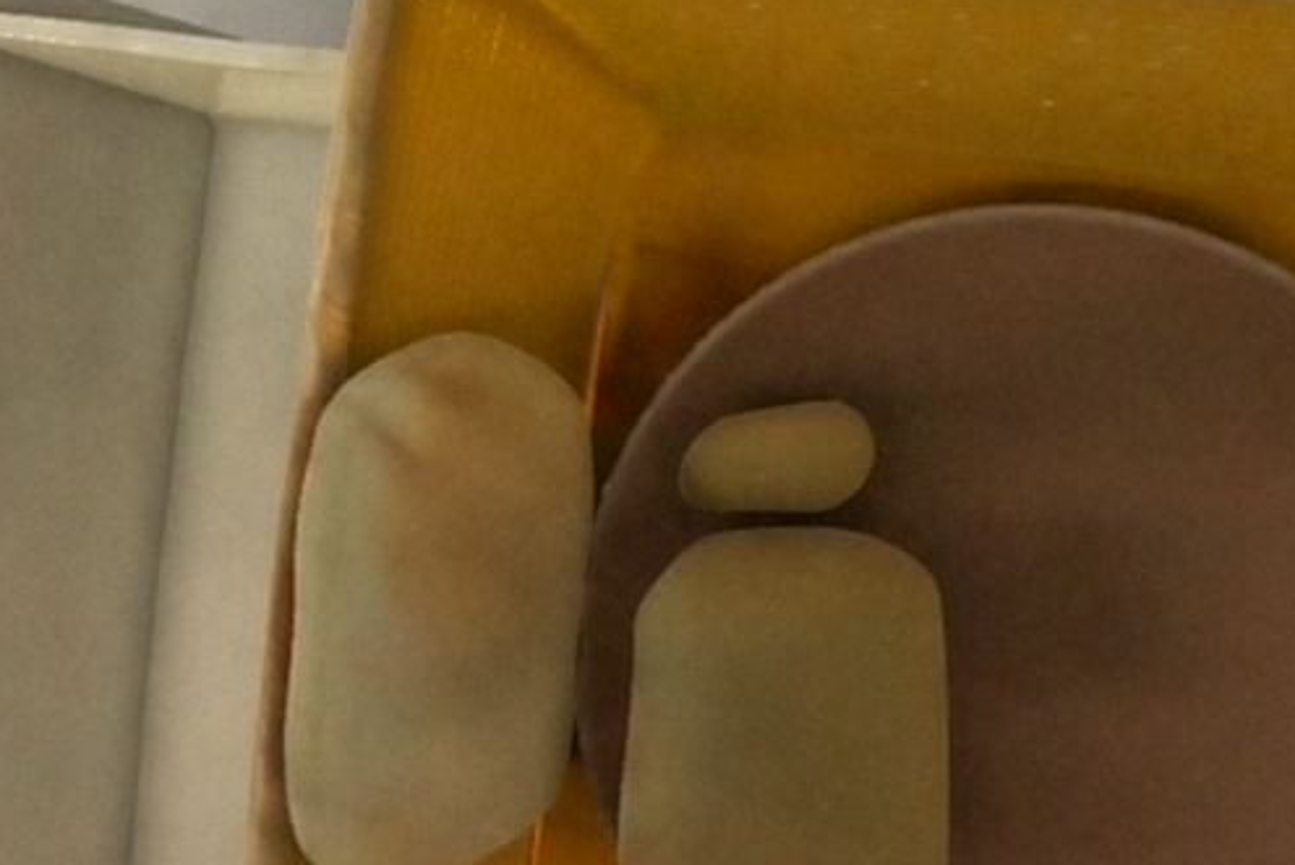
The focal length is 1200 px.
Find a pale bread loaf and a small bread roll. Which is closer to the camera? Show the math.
Pale bread loaf: pixel (400, 589), depth ≈ 22.9 cm
Small bread roll: pixel (737, 450), depth ≈ 25.1 cm
Comparison: 22.9 < 25.1
Closer: pale bread loaf
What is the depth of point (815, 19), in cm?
24.4
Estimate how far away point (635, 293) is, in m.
0.289
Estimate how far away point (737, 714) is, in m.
0.231
